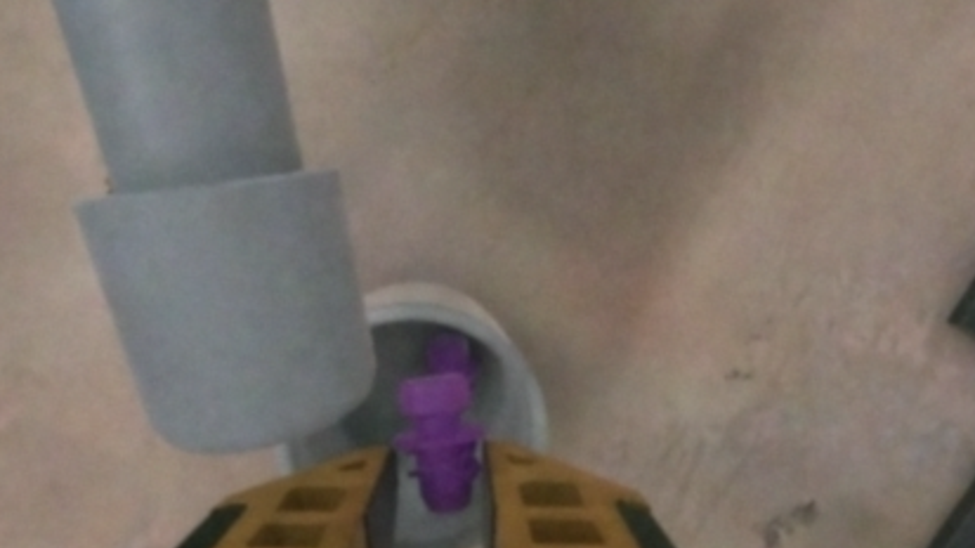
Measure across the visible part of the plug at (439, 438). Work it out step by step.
True span ~ 2.9 cm
Edge pixels: (439, 375), (439, 511)
Span in the image = 511 - 375 = 136 px
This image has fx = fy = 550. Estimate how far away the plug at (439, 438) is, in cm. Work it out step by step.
Depth = focal length * true span / span in the image = 550 * 2.9 / 136 = 11.7 cm
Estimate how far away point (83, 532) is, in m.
0.22
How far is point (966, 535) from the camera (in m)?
0.24
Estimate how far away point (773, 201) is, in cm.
21.9
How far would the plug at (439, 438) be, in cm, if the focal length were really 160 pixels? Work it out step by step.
Depth = focal length * true span / span in the image = 160 * 2.9 / 136 = 3.4 cm
